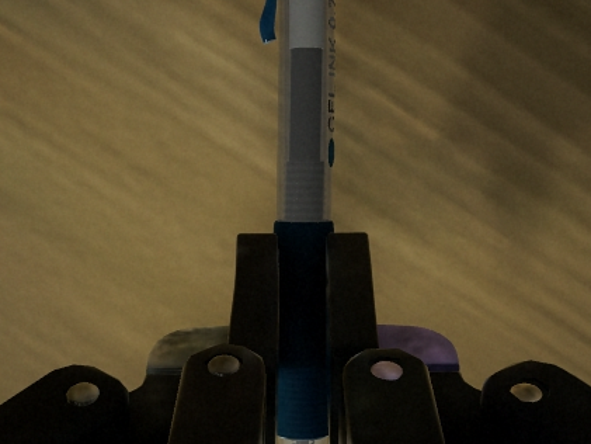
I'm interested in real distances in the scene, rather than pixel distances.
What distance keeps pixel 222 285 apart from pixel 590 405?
0.116m

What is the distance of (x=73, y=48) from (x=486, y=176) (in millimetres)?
96

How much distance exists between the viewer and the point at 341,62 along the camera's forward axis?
0.240 meters

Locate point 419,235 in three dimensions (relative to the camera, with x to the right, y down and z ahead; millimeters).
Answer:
(28, 3, 242)

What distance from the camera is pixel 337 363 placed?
0.521 ft

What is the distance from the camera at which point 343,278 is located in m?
0.175

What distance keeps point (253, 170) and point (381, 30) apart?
4.2 cm

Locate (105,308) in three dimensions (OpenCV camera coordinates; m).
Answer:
(-0.042, 0.019, 0.243)

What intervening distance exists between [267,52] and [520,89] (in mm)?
57

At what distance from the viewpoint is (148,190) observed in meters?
0.241

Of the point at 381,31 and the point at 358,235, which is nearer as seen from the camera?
the point at 358,235

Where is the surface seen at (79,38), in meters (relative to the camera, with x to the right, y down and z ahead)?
(-0.048, -0.041, 0.239)

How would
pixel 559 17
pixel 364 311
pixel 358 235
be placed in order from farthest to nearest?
pixel 559 17
pixel 358 235
pixel 364 311

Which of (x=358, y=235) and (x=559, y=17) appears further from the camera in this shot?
(x=559, y=17)

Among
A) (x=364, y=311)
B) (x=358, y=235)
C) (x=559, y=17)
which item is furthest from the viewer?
(x=559, y=17)

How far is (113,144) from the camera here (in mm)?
241

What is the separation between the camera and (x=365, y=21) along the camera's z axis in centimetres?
23.9

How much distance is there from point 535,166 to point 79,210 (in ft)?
0.335

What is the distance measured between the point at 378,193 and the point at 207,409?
109 mm

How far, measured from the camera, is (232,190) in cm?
24.1

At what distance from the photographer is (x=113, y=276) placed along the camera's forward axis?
9.54 inches

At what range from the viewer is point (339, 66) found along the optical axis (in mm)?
240
